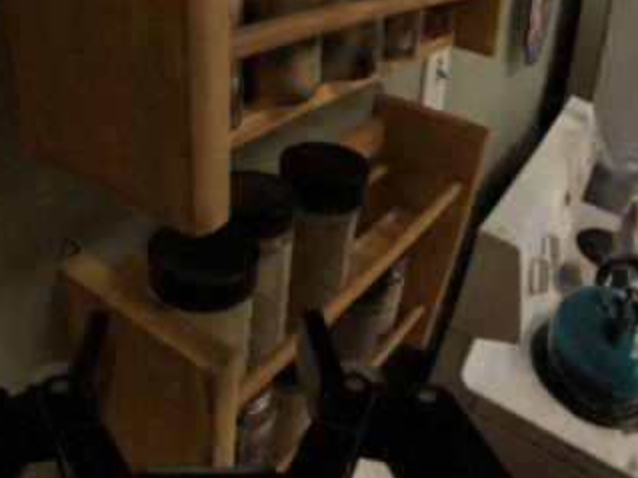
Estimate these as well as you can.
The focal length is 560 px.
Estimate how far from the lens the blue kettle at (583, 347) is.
approximately 73.2 centimetres
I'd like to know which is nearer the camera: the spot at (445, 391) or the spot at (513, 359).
the spot at (445, 391)
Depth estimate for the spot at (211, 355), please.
approximately 19.9 centimetres
